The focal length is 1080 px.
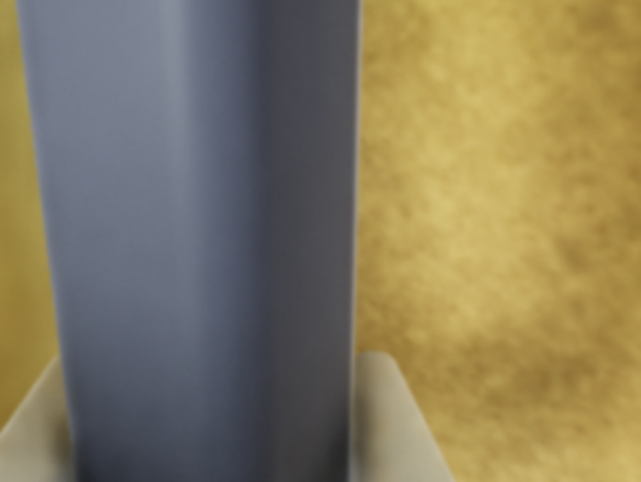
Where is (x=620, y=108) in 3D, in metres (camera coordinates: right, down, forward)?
(0.060, -0.026, 0.215)

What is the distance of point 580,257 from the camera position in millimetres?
235

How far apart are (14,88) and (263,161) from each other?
0.244ft

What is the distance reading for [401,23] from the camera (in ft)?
0.758

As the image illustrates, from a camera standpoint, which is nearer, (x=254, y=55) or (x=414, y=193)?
(x=254, y=55)

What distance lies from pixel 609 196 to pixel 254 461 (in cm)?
14.6

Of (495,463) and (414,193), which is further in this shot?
(495,463)

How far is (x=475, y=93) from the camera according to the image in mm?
230

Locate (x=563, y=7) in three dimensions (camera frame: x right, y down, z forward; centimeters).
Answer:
(4.8, -4.6, 21.2)

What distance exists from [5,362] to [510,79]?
119 millimetres

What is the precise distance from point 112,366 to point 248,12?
37 millimetres

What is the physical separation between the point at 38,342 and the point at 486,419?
0.135m

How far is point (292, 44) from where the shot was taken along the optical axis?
0.083 m

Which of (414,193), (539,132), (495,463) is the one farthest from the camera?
(495,463)

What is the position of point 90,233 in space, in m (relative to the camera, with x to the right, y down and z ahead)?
(-0.019, -0.001, 0.091)

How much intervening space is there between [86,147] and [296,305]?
0.023 meters

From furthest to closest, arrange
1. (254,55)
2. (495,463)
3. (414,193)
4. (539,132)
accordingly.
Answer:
(495,463), (414,193), (539,132), (254,55)

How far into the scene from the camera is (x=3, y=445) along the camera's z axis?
0.361ft

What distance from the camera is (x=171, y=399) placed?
0.095 metres

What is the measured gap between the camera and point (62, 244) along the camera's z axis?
0.093 meters

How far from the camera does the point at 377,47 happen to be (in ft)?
0.776

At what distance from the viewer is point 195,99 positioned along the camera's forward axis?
0.261 ft
